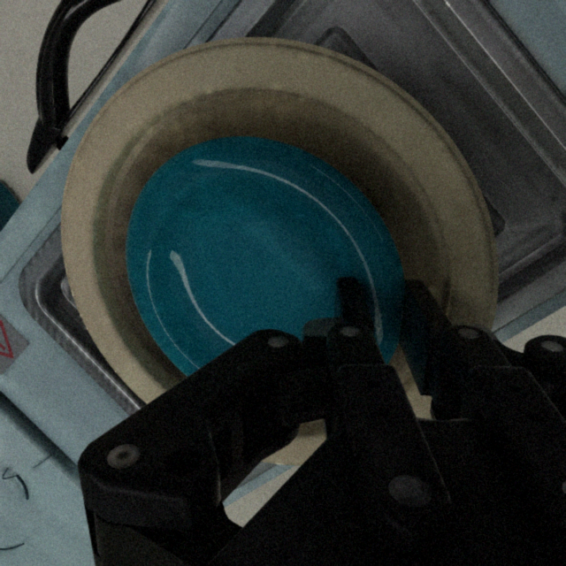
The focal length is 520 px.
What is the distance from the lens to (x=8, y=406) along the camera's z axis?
28.8cm

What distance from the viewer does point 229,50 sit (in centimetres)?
15.5

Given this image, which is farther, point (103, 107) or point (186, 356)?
point (186, 356)

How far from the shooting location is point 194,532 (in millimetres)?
83

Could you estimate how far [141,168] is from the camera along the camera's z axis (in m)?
0.195

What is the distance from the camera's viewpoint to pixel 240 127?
193 millimetres

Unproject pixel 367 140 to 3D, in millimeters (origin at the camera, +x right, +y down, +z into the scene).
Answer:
(28, -48, 174)

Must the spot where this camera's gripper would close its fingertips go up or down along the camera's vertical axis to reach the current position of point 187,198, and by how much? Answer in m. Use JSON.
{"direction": "up", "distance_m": 0.036}

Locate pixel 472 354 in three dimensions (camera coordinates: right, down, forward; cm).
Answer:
(4.4, 1.6, 11.9)

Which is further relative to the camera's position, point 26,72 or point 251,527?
point 26,72

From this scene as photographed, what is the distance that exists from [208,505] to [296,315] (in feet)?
0.359

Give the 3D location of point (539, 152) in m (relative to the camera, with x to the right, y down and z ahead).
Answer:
(0.088, -0.045, 0.178)

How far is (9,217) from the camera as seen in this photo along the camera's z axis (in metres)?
0.468

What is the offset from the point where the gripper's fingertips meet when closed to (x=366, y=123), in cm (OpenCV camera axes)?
(-0.7, -5.5, -2.1)

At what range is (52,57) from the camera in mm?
212

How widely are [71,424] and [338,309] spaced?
18.9 cm

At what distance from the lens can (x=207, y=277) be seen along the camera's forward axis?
0.195 m

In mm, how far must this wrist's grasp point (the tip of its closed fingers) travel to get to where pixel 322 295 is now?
19

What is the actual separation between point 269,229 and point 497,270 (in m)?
0.075

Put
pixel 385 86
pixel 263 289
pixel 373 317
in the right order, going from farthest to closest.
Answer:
1. pixel 263 289
2. pixel 373 317
3. pixel 385 86

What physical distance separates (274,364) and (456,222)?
78 millimetres

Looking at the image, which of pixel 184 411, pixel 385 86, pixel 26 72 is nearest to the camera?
pixel 184 411

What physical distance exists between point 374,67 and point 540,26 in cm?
5.2

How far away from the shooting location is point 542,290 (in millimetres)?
185

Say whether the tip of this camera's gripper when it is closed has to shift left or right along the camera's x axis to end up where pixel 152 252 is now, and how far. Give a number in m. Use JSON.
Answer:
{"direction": "left", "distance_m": 0.079}

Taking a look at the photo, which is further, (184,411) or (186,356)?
(186,356)

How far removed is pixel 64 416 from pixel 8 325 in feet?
0.187
